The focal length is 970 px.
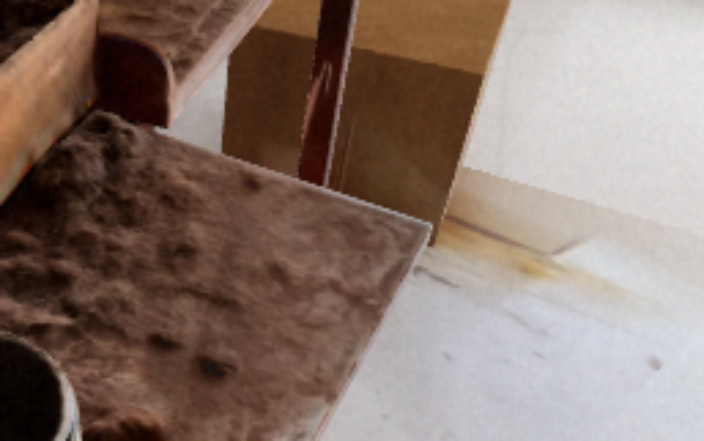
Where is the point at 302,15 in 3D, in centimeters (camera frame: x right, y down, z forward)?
(-9.6, -36.9, 182.0)

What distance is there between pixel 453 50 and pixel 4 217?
47.91 inches

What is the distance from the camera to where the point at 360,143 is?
6.133 feet

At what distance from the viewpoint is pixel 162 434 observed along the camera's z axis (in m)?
0.555

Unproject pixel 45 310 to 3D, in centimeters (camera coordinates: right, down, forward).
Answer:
(-19.7, 5.7, 60.3)

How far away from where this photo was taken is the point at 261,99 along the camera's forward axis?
1.861 meters

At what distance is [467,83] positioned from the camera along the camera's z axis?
174.7cm

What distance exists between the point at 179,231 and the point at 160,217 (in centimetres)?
1.9

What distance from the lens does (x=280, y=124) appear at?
1884 mm

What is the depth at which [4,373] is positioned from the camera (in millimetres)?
372

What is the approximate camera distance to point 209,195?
2.412ft

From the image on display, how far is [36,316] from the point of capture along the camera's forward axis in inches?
23.55

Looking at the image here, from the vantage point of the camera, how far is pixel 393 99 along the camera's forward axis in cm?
179.8

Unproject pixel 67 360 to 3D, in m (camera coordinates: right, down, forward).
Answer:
(-0.178, 0.087, 0.587)
